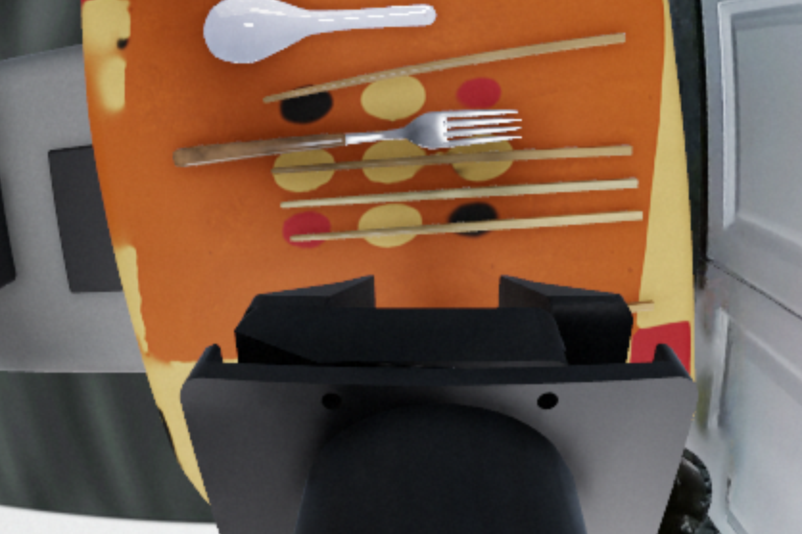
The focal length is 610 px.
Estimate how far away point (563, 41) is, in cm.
36.5
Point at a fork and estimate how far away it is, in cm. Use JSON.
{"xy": [438, 137], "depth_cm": 37.7}
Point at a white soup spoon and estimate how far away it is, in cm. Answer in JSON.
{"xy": [261, 16], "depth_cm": 35.0}
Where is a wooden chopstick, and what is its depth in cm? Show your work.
Location: (507, 225)
Endpoints: (290, 238), (642, 214)
Size in pixels = √((642 − 290)² + (238 − 214)²) = 353 px
Actual size ≈ 23.2 cm
Distance = focal length × actual size / size in pixels = 610 × 23.2 / 353 = 40.1 cm
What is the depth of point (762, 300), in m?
0.713
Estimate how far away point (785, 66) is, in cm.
61.3
